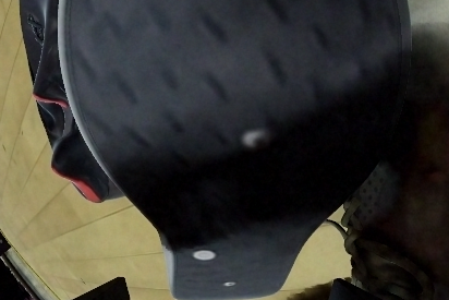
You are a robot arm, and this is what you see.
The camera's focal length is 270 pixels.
How far must the jaws travel forward to reach the level of pixel [100, 192]? I need it in mm. Leave out the unit. 114
Please report the up or down distance, in the wrist camera image, between the gripper's pointing line and pixel [100, 192]. I need it in mm. Leave out the unit. Positive means up. +2
If you want to line up with pixel [100, 192], is it a left or a right move? left
Should the TCP slide left or right to align with pixel [172, 278]? left
In gripper-forward terms, how far away is pixel [172, 278] from the tips? I need it in mm. Leave out the unit. 41
